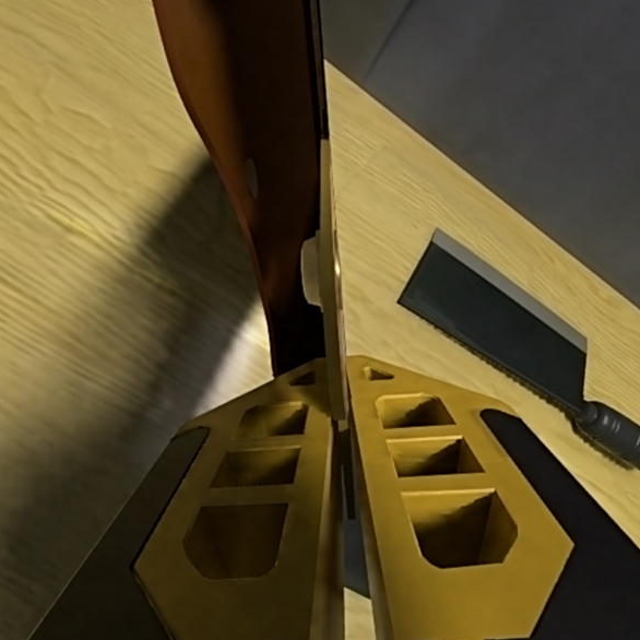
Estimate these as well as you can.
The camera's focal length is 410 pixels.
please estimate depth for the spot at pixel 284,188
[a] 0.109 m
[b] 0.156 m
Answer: b
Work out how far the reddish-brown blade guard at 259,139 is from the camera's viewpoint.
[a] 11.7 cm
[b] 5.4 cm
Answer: a
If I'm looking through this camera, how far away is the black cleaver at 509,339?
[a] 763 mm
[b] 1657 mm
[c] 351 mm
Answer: c
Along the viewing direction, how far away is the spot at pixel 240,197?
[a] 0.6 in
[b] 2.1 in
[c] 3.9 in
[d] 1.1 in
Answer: c
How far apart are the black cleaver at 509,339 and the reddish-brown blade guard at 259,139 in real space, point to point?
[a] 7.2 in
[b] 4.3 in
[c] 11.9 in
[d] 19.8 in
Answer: c
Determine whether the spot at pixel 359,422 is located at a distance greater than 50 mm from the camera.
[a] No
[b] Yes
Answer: b
